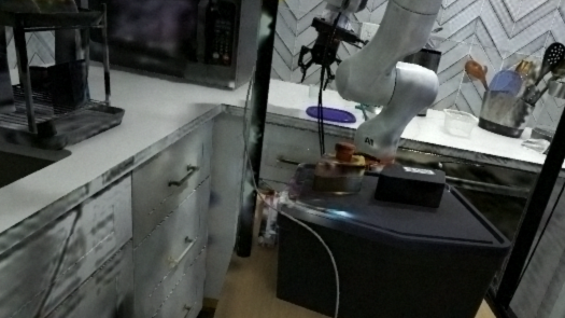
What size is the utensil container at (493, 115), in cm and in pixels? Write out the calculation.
True span: about 19.1 cm
Opposite edges: (481, 106), (527, 121)
Span in pixels = sqrt((527 - 481)^2 + (121 - 106)^2) = 48 px
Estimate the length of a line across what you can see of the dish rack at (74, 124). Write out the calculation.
True span: about 26.0 cm
Opposite edges: (53, 13), (59, 149)
Span in pixels = sqrt((59 - 53)^2 + (149 - 13)^2) = 136 px
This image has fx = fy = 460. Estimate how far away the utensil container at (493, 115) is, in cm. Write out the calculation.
Depth = focal length * true span / span in pixels = 460 * 19.1 / 48 = 183.0 cm
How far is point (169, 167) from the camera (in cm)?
119.1
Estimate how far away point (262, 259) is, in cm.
100.3
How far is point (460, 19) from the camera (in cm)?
190.4
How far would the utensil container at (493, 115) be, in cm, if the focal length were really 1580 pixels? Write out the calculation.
Depth = focal length * true span / span in pixels = 1580 * 19.1 / 48 = 628.7 cm
